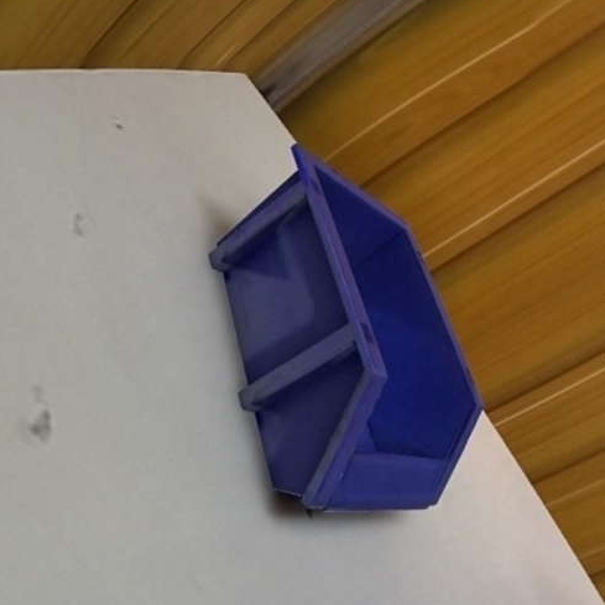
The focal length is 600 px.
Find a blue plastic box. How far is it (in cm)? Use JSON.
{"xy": [410, 406], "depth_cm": 35.5}
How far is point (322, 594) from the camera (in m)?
0.265
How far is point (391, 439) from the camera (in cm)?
35.7
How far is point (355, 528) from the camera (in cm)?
31.3
